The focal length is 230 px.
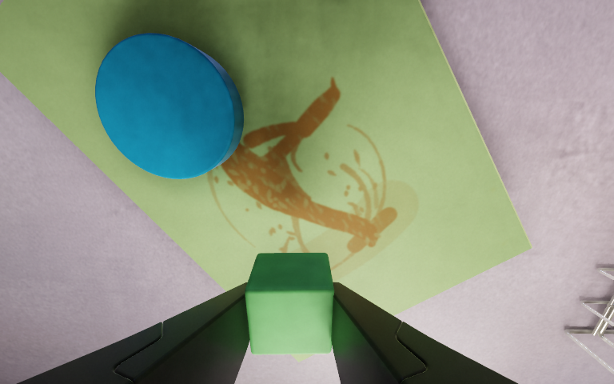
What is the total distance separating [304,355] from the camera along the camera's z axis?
5.95 inches

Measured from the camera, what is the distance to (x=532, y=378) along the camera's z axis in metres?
0.199

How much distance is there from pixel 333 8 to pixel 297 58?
0.074 ft

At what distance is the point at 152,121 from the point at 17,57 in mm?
68

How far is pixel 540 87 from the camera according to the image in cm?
12.6

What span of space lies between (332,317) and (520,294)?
18.7 cm

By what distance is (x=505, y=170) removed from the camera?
0.140 m

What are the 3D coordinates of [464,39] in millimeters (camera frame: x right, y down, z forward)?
(82, -80, 118)

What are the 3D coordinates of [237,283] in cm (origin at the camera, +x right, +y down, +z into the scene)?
(-4.1, 5.4, 13.2)

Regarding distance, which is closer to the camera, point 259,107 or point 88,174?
point 259,107

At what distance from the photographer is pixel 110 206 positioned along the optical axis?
0.144m

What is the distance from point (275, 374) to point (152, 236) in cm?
15.3

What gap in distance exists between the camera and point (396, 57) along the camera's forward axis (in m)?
0.093

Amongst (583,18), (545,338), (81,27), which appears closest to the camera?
(81,27)

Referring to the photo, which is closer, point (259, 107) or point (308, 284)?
point (308, 284)

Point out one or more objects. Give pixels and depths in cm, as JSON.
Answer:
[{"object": "blue round disc", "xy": [141, 90], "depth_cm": 8.5}, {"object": "silver wire rack", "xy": [599, 330], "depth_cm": 17.7}]

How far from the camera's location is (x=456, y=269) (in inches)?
4.99

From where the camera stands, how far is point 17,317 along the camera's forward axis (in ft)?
0.560
